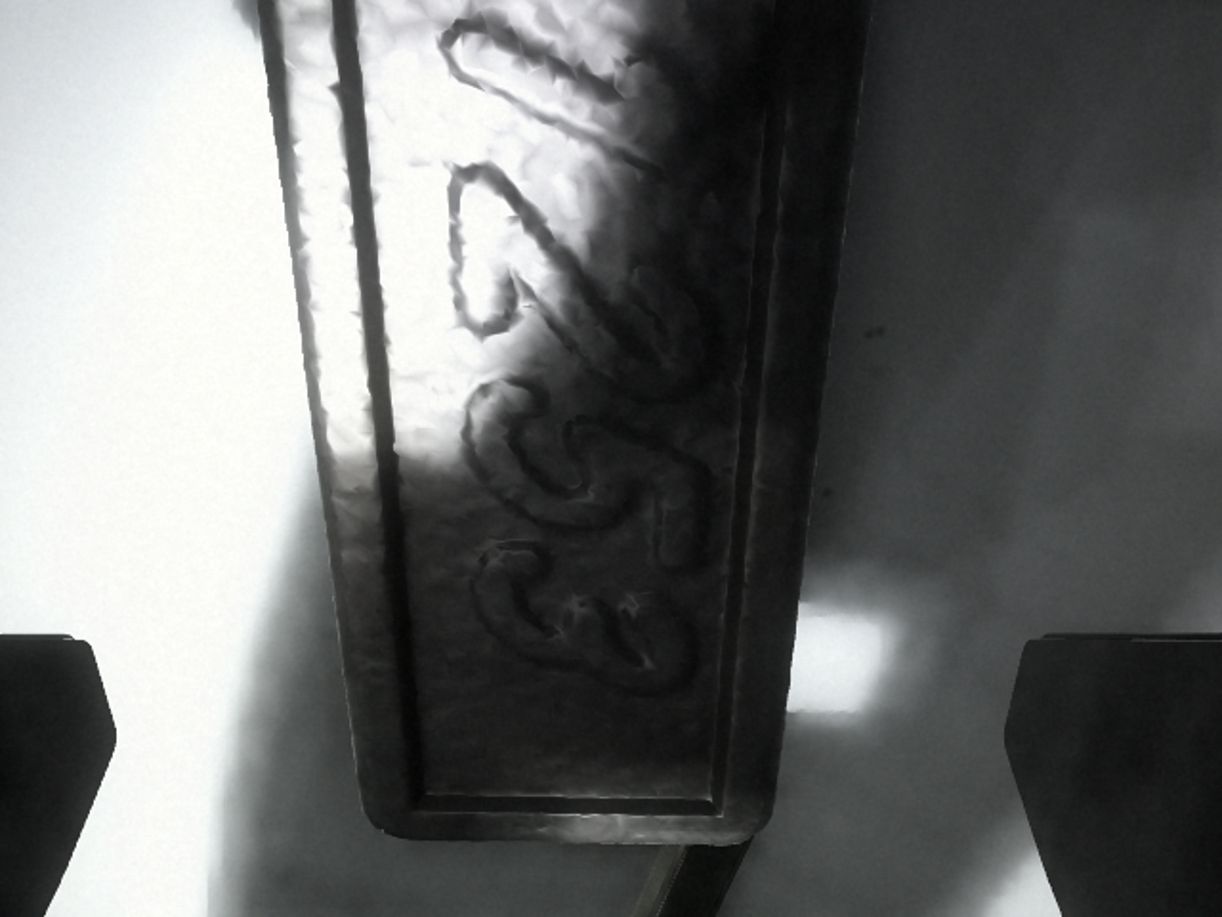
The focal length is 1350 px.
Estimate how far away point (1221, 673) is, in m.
0.075
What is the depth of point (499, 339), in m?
0.126
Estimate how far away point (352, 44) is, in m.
0.110
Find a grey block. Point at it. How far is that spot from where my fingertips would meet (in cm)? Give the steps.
Where the fingertips would meet: at (558, 684), depth ≈ 11.1 cm
Grey block: at (629, 264), depth ≈ 12.2 cm
Ahead = object depth - fingertip depth = 12.2 - 11.1 = 1.1 cm
Right of the fingertips ≈ 0.6 cm
Down from the fingertips ≈ -3.6 cm
Straight-line distance = sqrt(ahead^2 + right^2 + down^2) = sqrt(1.1^2 + 0.6^2 + (-3.6)^2) = 3.8 cm
